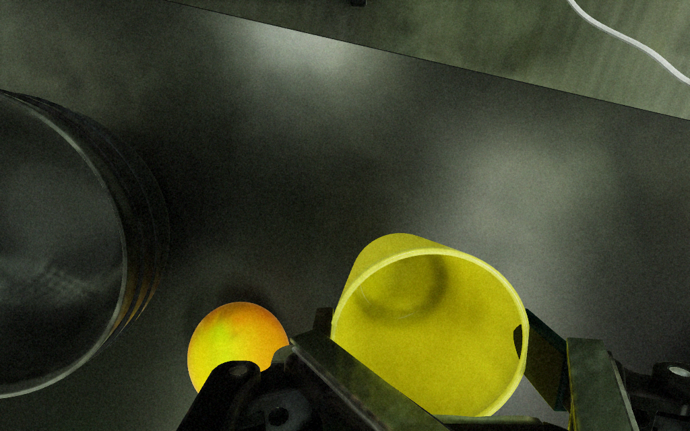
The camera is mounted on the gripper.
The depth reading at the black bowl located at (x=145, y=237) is 20.3cm.
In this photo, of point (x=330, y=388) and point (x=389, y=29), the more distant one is point (x=389, y=29).
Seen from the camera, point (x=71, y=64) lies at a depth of 26.3cm.
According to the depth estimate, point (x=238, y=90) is 26.5cm from the camera.
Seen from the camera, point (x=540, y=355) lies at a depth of 13.3cm.
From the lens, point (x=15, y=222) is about 24.1cm away.
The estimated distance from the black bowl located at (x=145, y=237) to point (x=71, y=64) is 15.8cm.
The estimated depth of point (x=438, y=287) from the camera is 22.5cm.
